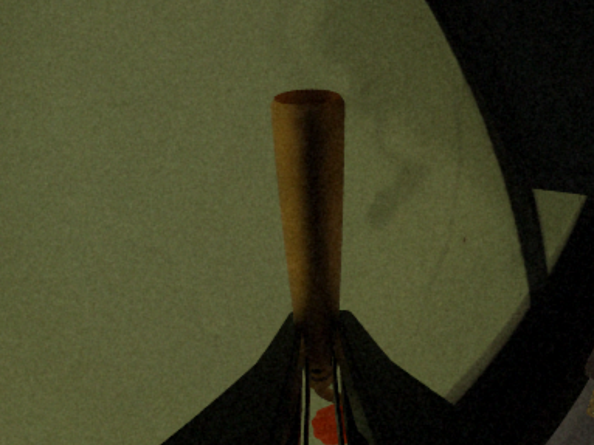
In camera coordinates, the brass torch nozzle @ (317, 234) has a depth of 0.057 meters.
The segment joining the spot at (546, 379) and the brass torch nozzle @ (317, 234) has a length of 0.550 meters.
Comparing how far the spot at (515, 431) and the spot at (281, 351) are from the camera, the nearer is the spot at (281, 351).
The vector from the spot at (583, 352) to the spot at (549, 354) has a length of 0.065 meters.
